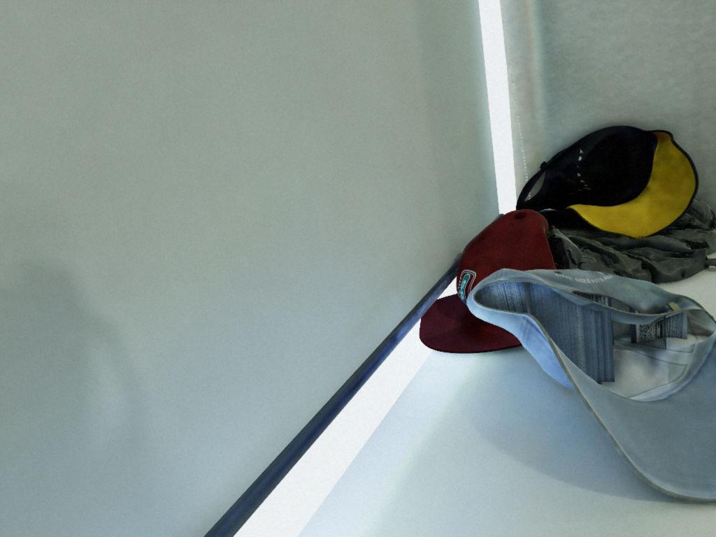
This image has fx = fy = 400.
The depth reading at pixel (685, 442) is two hundred seventy-five millimetres.
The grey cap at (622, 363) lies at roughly three hundred sixty-seven millimetres from the camera.
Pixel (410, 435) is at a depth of three hundred fifty-six millimetres.
